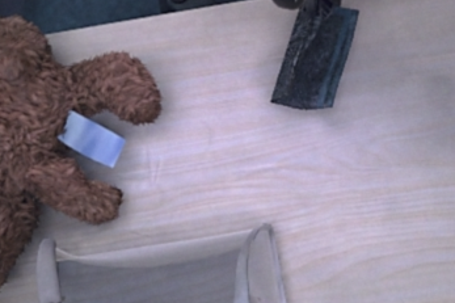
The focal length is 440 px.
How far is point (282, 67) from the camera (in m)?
0.537
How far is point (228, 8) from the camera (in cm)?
60.0
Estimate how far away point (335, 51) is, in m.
0.548
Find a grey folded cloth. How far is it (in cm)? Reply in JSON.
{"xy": [303, 64], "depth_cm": 54.5}
